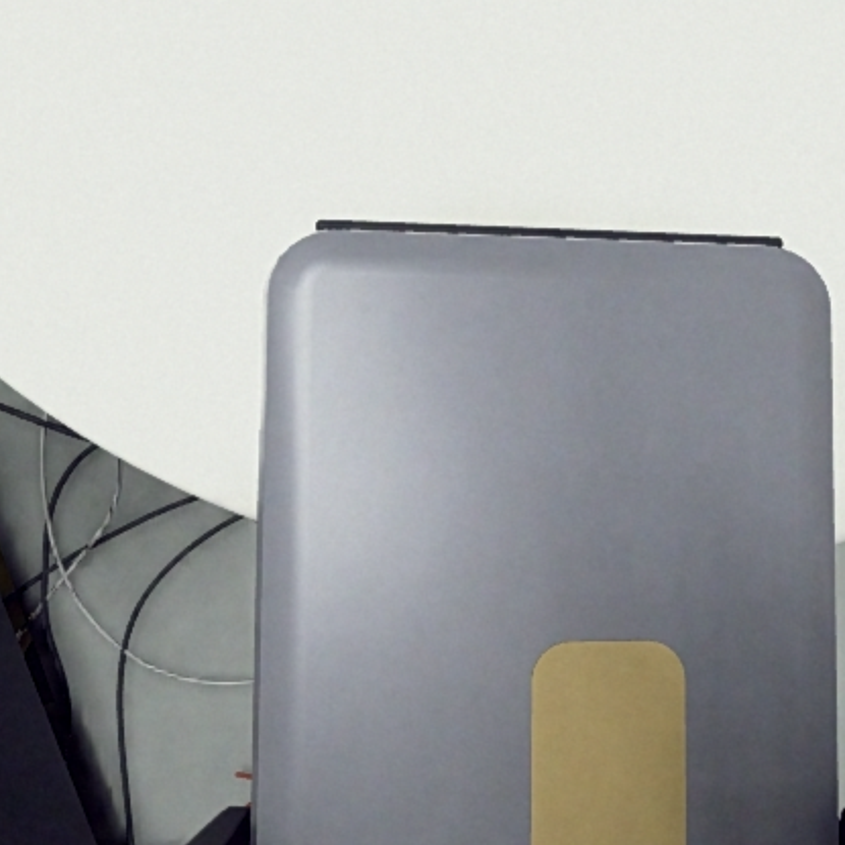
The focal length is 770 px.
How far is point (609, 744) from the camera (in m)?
0.079
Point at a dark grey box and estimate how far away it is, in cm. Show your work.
Position in the image: (550, 713)
Endpoints: (255, 632), (836, 632)
Span in pixels = 836 - 255 = 581 px
True span ≈ 6.1 cm
Distance = focal length · true span / span in pixels = 770 · 6.1 / 581 = 8.1 cm
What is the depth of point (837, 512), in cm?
12.9
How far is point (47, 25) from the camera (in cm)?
12.5
